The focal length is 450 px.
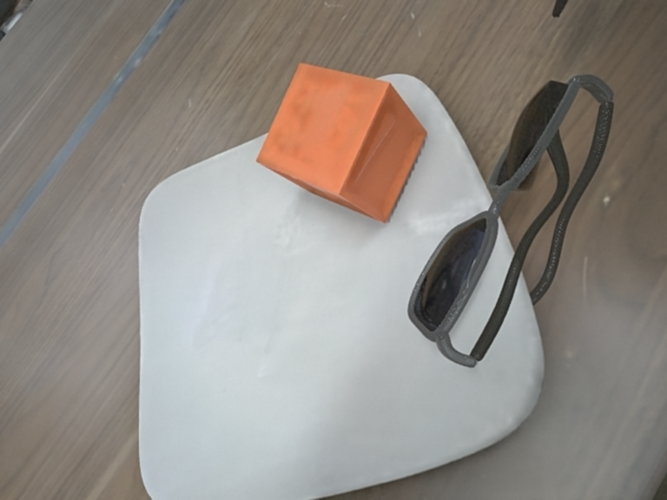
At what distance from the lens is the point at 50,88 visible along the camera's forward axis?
0.459 metres

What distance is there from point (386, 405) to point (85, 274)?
249mm

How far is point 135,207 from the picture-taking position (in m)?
0.342

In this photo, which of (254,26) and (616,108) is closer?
(616,108)

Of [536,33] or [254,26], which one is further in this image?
[254,26]

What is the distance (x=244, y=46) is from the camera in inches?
14.28

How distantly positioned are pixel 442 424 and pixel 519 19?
23.5 centimetres

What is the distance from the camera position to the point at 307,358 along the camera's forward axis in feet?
0.776

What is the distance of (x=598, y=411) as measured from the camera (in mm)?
185

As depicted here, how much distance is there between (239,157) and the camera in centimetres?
29.6

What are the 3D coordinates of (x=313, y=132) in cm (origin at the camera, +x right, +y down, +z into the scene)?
(-0.9, -5.5, 21.2)

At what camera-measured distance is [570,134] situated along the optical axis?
9.14 inches

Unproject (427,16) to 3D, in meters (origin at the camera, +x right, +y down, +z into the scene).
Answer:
(0.062, -0.155, 0.299)

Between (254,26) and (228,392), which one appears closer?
(228,392)

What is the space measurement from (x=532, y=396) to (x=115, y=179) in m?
0.334

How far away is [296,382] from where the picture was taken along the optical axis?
234mm

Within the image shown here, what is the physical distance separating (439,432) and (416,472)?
18mm
